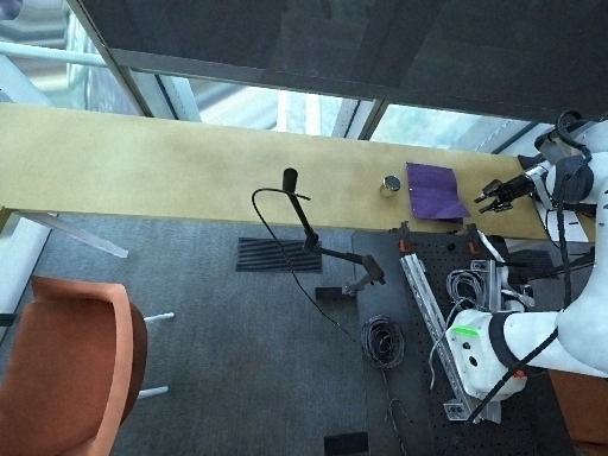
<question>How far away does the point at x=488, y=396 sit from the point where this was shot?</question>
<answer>48.5 centimetres</answer>
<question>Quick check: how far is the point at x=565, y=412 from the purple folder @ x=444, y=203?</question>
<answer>110.1 centimetres</answer>
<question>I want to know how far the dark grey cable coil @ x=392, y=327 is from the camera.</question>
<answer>69.1 centimetres</answer>
